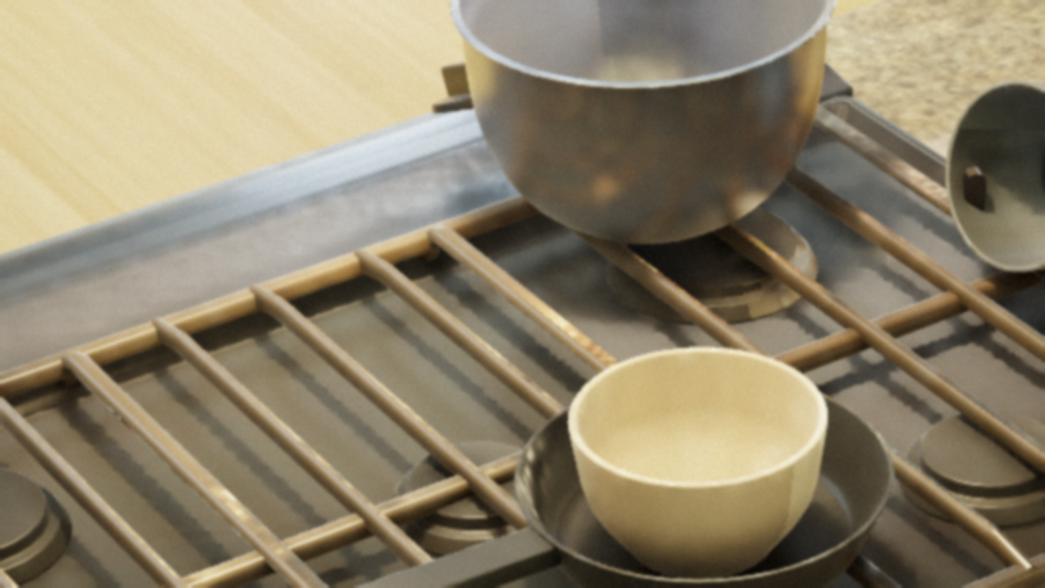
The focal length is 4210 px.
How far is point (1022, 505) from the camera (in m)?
1.99
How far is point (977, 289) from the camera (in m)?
2.13
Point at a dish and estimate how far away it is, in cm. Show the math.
Location: (668, 477)
Endpoints: (576, 463), (819, 463)
Size in pixels = 819 - 576 = 243 px
Physical size ~ 10.8 cm
Depth = focal length * physical size / size in pixels = 4210 * 10.8 / 243 = 187.1 cm
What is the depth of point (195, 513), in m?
2.04
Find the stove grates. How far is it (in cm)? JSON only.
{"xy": [273, 302], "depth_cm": 214.1}
